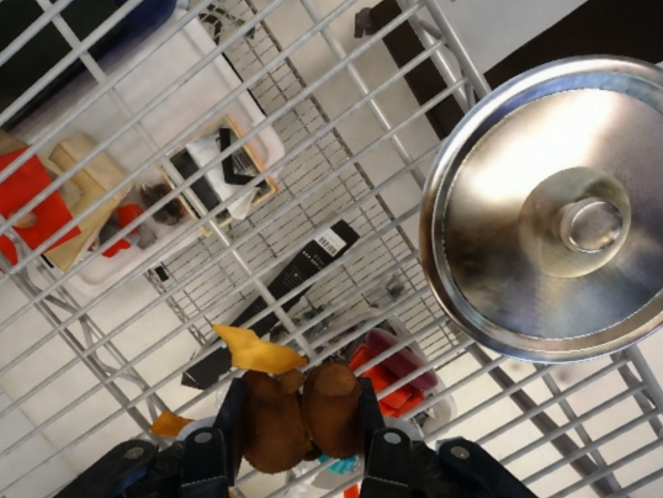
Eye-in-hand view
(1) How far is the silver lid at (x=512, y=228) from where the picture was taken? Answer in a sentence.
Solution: Judging by eye, the silver lid at (x=512, y=228) is 11.9 cm from the camera.
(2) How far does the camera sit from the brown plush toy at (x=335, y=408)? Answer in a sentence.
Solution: The brown plush toy at (x=335, y=408) appears at a camera distance of 12.7 cm.
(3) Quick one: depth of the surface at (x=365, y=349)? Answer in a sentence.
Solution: The camera's distance to the surface at (x=365, y=349) comes out to 64.8 cm.
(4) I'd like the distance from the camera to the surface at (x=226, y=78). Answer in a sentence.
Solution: From the lens, the surface at (x=226, y=78) is about 56.3 cm away.
